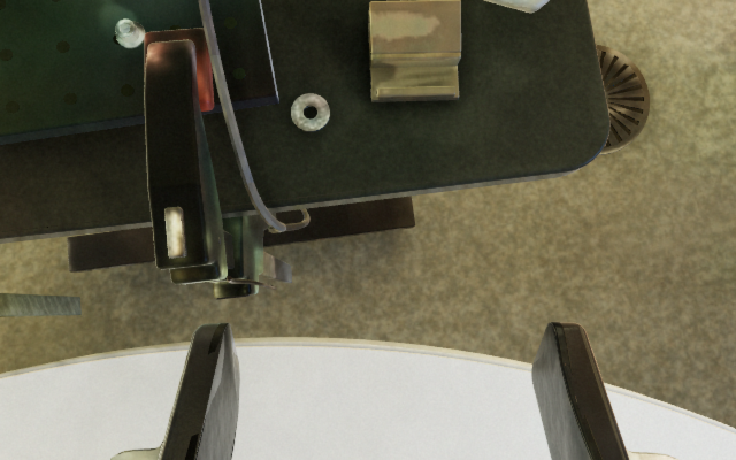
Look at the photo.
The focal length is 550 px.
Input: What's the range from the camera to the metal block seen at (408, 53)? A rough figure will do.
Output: 26 cm
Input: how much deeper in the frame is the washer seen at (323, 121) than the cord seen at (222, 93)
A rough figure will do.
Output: 4 cm
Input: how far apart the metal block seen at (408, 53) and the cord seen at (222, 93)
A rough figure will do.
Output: 9 cm
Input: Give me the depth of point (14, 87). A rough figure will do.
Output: 25 cm
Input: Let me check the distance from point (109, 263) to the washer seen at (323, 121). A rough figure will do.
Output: 82 cm
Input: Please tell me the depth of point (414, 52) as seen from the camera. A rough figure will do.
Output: 26 cm
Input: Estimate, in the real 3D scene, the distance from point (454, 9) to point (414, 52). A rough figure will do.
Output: 3 cm
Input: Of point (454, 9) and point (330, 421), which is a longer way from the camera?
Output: point (330, 421)
